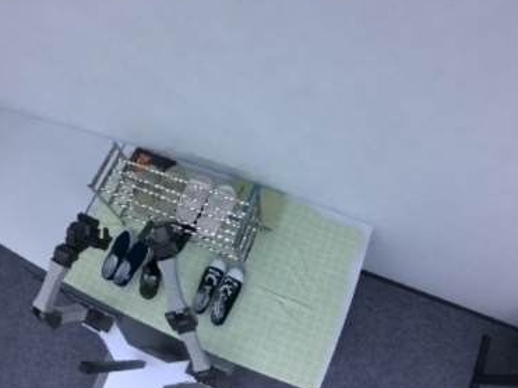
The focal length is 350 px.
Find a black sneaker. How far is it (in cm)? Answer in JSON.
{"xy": [151, 289], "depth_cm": 149.6}
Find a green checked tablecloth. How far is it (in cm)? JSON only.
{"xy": [302, 331], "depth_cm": 144.6}
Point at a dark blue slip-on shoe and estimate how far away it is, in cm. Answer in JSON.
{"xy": [111, 260], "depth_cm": 161.6}
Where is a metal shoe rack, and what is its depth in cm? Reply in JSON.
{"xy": [259, 215], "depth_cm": 145.4}
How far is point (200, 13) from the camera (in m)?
0.842
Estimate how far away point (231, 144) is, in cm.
145.1
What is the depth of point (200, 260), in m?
1.599
